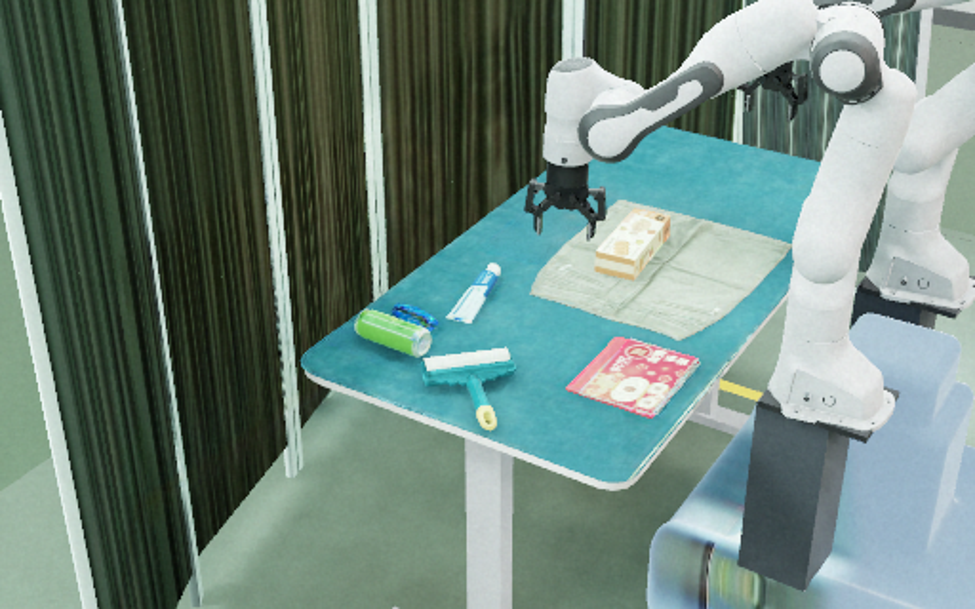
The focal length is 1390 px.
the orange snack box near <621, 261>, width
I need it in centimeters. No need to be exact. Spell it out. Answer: Ten centimetres
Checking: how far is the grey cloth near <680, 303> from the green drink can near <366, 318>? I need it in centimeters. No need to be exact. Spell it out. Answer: Sixty-four centimetres
